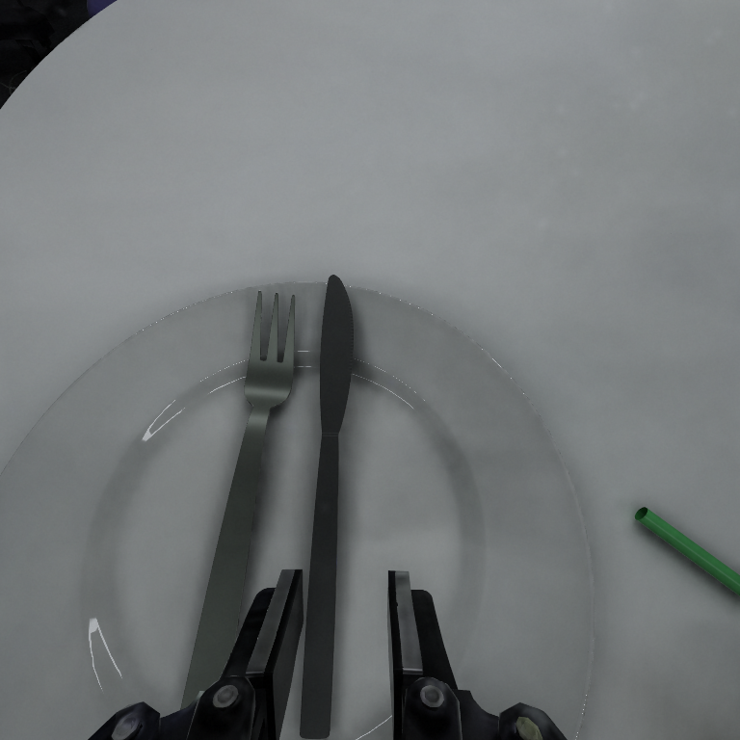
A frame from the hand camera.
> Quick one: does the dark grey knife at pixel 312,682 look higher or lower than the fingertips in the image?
lower
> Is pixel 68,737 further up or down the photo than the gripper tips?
down
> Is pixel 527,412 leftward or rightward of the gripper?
right
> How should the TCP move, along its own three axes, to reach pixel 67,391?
left by 138mm; up by 61mm; forward by 56mm
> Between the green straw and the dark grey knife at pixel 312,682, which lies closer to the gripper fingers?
the dark grey knife
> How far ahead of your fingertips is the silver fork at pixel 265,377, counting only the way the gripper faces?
79mm
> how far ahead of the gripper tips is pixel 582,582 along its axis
16mm
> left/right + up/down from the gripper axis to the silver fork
left by 49mm; up by 64mm
